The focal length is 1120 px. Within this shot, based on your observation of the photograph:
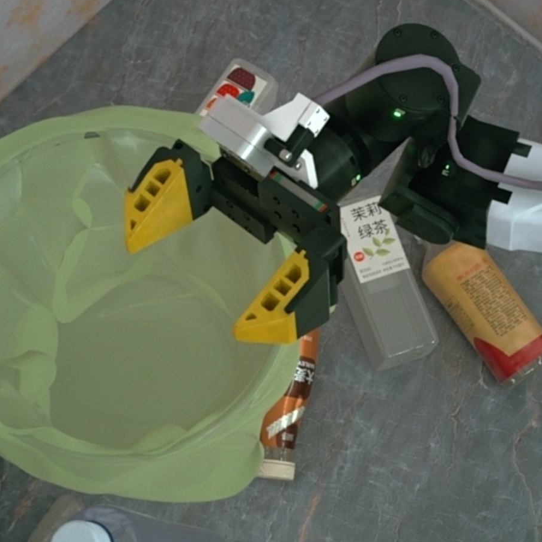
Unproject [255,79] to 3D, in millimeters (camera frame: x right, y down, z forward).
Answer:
(-16, -192, 1125)

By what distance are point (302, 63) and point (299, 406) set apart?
0.385m

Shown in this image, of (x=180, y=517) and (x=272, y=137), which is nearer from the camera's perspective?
(x=272, y=137)

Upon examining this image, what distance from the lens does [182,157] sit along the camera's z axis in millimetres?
730

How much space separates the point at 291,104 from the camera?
66.0cm

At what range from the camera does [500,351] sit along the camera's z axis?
3.497 ft

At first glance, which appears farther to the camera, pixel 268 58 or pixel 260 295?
pixel 268 58

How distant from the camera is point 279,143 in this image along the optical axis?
0.657 meters

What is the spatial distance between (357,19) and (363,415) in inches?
17.26

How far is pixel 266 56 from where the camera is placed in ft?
3.947

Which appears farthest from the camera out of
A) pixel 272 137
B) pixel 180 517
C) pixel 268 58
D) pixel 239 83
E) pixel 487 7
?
pixel 487 7

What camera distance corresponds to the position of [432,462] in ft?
3.535

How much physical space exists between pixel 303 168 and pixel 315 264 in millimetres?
64

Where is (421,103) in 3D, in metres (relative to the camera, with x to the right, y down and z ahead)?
(0.091, -0.101, 0.678)

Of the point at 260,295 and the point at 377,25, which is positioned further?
the point at 377,25

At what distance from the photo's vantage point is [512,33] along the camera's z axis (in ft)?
4.302

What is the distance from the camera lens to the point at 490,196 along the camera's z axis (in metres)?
0.741

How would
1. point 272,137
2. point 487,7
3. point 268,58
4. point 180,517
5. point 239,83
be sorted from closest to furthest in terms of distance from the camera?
point 272,137, point 180,517, point 239,83, point 268,58, point 487,7

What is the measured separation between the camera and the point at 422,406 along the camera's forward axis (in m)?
1.095

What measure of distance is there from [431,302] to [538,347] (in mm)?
121

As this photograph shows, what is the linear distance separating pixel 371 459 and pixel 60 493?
0.969 ft

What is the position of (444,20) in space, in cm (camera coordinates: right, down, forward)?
(19.1, -27.5, 123.8)

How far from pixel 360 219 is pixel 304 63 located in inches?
8.33
